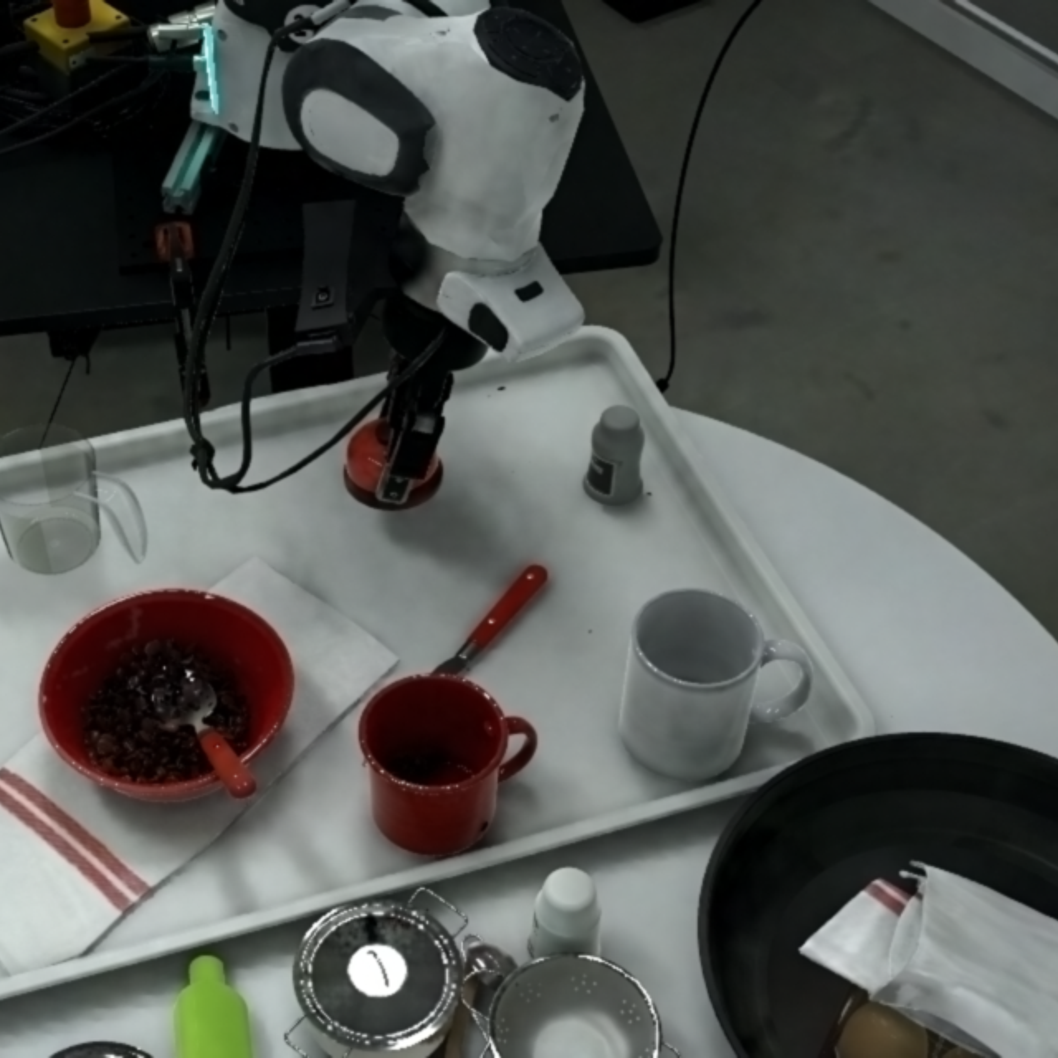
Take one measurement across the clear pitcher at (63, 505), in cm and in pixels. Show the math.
Real size: about 10.7 cm
Endpoints: (53, 423), (71, 570)
Size in pixels = sqrt((71 - 53)^2 + (570 - 423)^2) = 148 px
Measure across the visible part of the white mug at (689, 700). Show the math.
Real size: about 12.2 cm
Endpoints: (641, 765), (753, 615)
Size in pixels = sqrt((753 - 641)^2 + (765 - 615)^2) = 187 px
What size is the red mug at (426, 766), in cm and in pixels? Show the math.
Real size: about 11.2 cm
Endpoints: (383, 836), (477, 686)
Size in pixels = sqrt((477 - 383)^2 + (836 - 686)^2) = 177 px
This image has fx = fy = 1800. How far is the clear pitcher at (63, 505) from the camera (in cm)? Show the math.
Depth = focal length * real size / size in pixels = 1800 * 10.7 / 148 = 130.1 cm
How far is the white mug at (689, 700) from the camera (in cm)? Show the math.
Depth = focal length * real size / size in pixels = 1800 * 12.2 / 187 = 117.4 cm
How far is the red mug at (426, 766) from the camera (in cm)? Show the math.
Depth = focal length * real size / size in pixels = 1800 * 11.2 / 177 = 113.9 cm
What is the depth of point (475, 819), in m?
1.11
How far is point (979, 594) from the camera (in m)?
1.27
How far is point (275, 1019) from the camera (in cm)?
106.6
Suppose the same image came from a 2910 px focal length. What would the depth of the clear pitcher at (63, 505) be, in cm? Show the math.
Depth = focal length * real size / size in pixels = 2910 * 10.7 / 148 = 210.4 cm
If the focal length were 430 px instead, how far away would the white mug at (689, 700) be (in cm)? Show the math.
Depth = focal length * real size / size in pixels = 430 * 12.2 / 187 = 28.1 cm
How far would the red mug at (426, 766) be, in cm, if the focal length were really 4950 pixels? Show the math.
Depth = focal length * real size / size in pixels = 4950 * 11.2 / 177 = 313.2 cm
